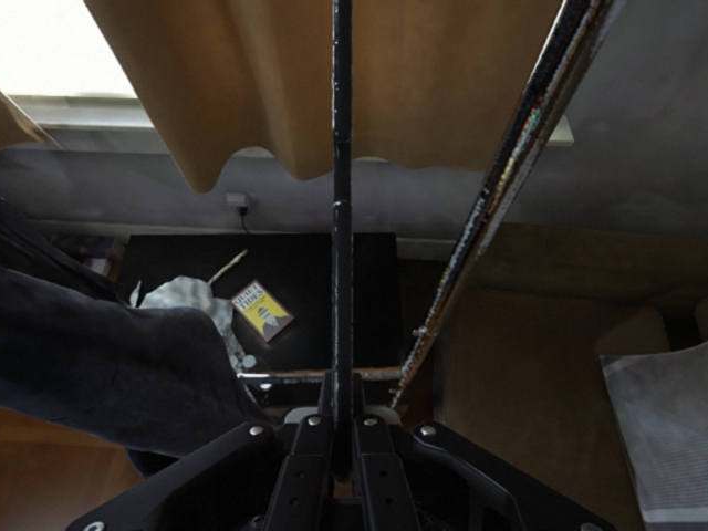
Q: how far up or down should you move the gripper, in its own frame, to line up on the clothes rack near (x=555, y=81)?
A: up 13.8 centimetres
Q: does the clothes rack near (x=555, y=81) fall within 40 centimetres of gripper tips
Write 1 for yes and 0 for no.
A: 1
